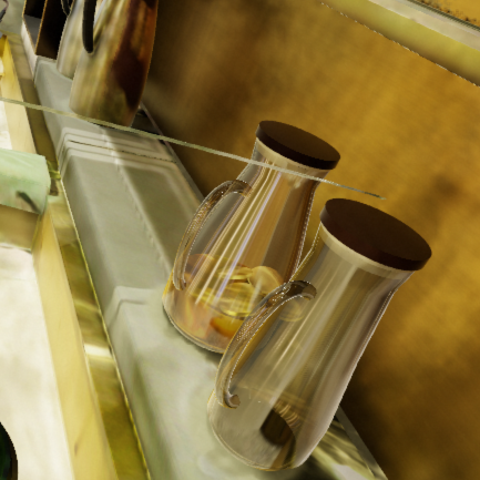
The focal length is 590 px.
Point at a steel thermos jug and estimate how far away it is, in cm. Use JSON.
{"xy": [119, 90], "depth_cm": 105.2}
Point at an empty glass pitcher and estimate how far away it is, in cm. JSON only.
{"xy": [320, 318], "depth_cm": 44.5}
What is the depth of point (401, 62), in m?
0.61
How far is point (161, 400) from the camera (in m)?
0.55
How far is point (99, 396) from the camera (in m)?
0.62
